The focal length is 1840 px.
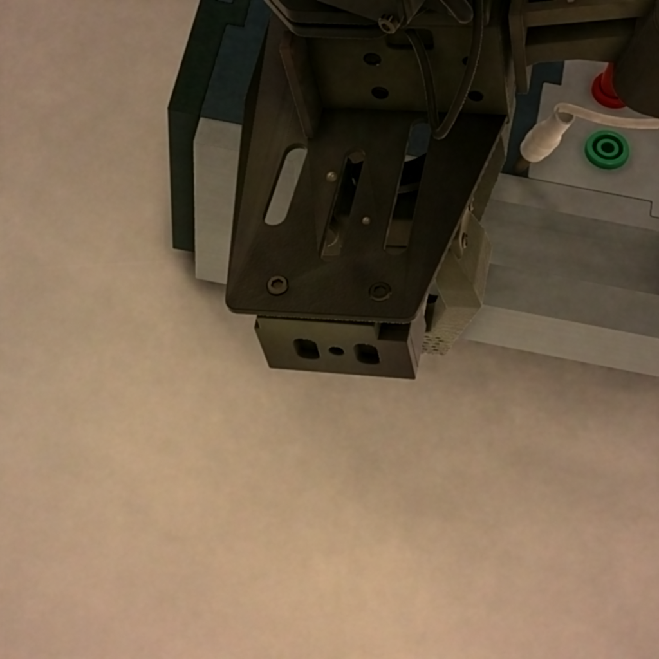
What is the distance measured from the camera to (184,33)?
67.4 centimetres

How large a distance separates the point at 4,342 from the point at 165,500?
0.078 meters

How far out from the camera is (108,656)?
54.8 centimetres

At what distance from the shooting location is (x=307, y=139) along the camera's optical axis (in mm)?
442

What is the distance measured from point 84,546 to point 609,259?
0.183 meters

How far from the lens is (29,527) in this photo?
56.8 cm

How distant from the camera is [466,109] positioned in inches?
17.24

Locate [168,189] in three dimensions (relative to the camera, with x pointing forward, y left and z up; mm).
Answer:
(637, 56, 49)

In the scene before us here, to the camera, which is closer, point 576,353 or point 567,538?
point 576,353

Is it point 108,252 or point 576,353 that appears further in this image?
point 108,252

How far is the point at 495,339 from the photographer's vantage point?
0.538 metres

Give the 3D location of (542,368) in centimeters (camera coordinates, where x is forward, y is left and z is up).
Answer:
(60.8, -7.1, -1.3)

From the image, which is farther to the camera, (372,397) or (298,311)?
(372,397)

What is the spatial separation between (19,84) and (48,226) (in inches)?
2.48

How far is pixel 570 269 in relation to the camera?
566mm

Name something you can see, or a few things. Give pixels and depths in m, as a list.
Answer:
- white plug (537, 141): 0.519 m

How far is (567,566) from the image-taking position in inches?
22.49

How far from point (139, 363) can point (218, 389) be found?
27mm
